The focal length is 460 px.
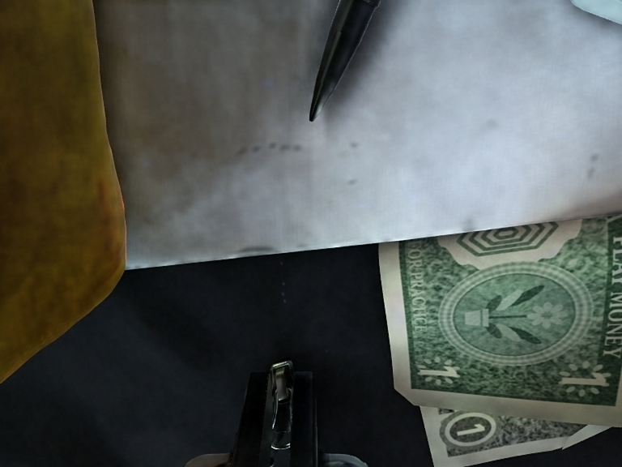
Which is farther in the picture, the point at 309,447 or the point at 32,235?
the point at 309,447

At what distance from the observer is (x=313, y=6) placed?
9.2 centimetres

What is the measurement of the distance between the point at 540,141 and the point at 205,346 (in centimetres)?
10.4

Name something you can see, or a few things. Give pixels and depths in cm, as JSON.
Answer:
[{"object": "writing utensil", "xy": [337, 43], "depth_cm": 8.8}]

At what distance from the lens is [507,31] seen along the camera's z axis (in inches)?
3.70

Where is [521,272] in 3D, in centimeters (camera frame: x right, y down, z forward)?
(5.4, 1.0, 11.6)

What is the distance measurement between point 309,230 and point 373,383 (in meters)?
0.063

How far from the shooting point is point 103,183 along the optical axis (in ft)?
0.273

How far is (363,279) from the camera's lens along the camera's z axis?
133 millimetres

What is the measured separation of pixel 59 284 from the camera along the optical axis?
0.248 feet

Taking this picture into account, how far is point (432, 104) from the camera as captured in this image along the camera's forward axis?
99 millimetres

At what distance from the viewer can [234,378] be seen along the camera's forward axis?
14.0cm

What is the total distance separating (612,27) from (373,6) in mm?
50

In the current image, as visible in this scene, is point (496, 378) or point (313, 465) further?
point (496, 378)

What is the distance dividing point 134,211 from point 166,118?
0.078ft

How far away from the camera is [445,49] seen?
0.095 meters

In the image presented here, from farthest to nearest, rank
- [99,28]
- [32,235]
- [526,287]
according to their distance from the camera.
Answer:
[526,287] → [99,28] → [32,235]

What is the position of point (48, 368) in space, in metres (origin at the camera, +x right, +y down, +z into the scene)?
(-0.080, 0.041, 0.139)
